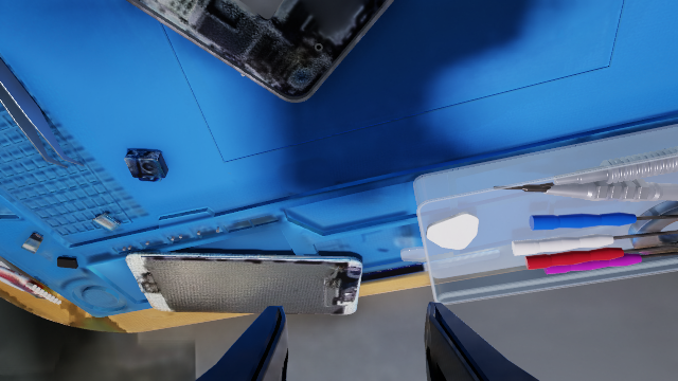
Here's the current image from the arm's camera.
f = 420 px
> aligned with the detached phone screen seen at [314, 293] within 5 centimeters?
no
> Can you confirm the jaws are lined up with the white triangular pick to within 5 centimeters?
no
> Tell me the sideways offset of the grey ring seen at [639, 228] relative to the end effector.
right 16.5 centimeters
> To point the jaws dead-on at the steel tweezers, how much should they move horizontally and vertically in the gripper's frame?
left 14.2 centimeters, up 3.9 centimeters
> Quick sanity check: is the red screwdriver seen at [599, 255] closer than 49 centimeters to the end effector tips?
yes
> Calculate the end-effector-frame translation, excluding approach, that aligns the gripper with the spot at pixel [622, 125].
right 13.2 centimeters, up 2.8 centimeters
